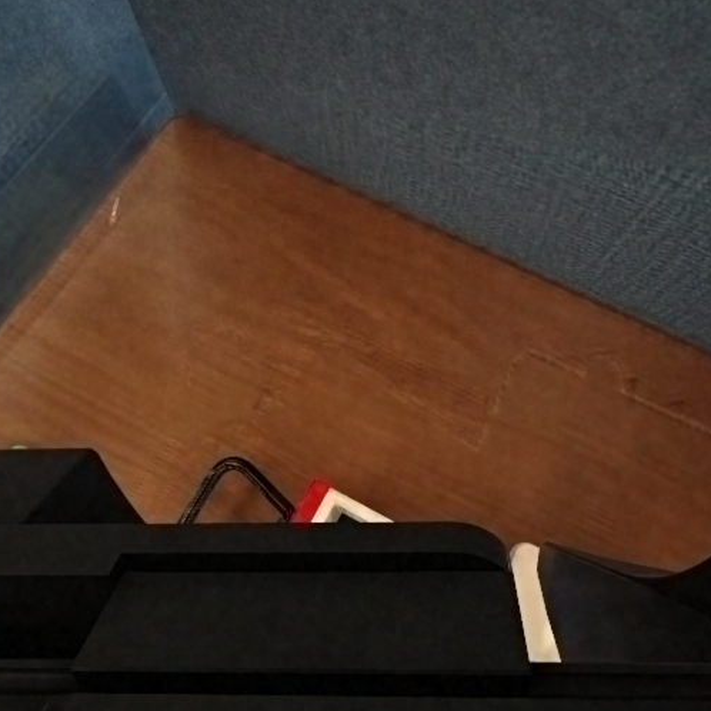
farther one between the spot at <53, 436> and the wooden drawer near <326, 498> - the spot at <53, 436>
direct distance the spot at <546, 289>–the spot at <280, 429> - 22.6 centimeters
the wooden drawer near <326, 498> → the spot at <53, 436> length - 21.3 centimeters
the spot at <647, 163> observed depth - 29.6 centimeters
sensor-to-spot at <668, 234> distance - 32.9 centimeters
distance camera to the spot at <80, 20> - 45.6 centimeters
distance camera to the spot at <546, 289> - 41.1 centimeters
